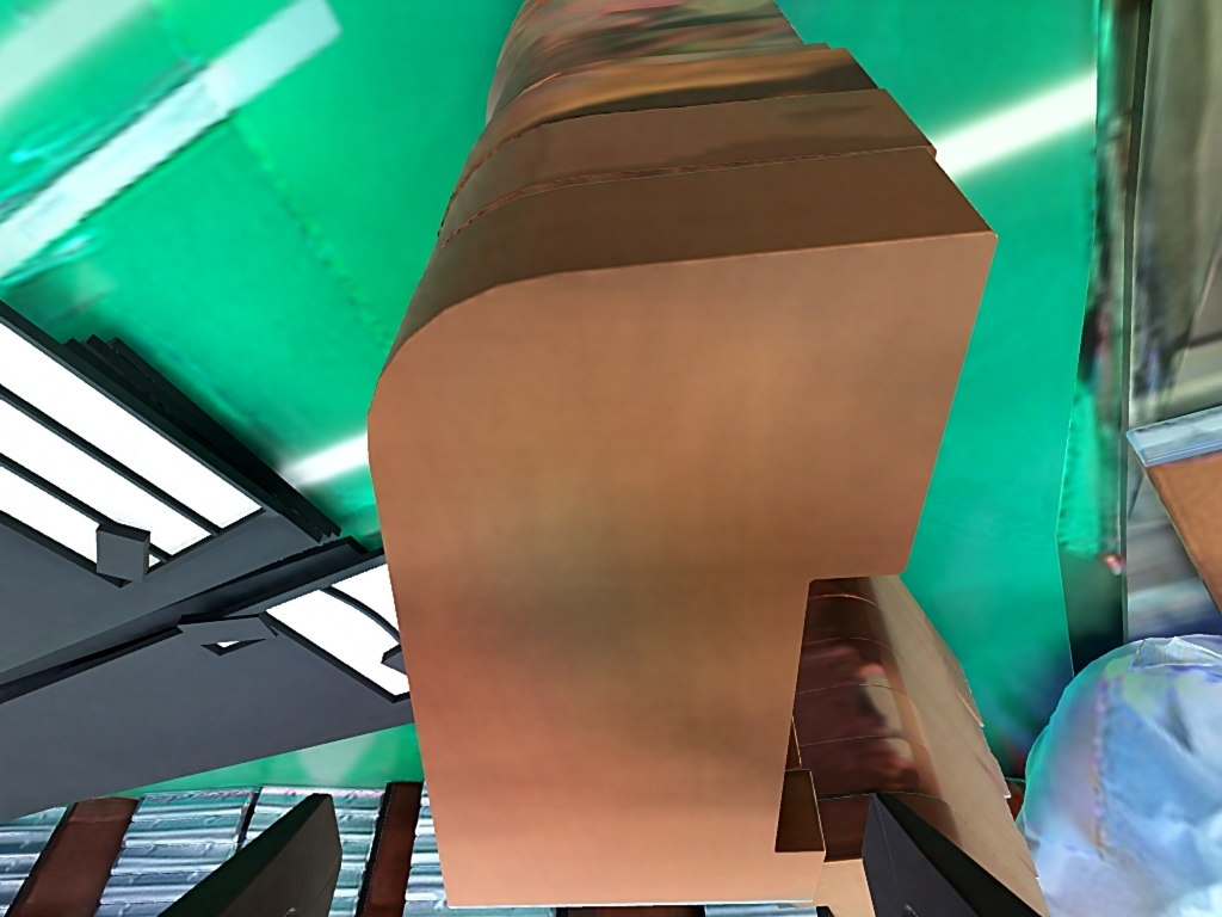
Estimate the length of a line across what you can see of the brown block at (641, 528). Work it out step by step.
Physical span ≈ 5.1 cm
Edges: (381, 533), (918, 524)
Apparent span = √((918 - 381)² + (533 - 524)²) = 537 px
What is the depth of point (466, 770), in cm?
10.6
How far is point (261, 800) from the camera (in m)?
0.45
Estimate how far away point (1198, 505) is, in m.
0.24
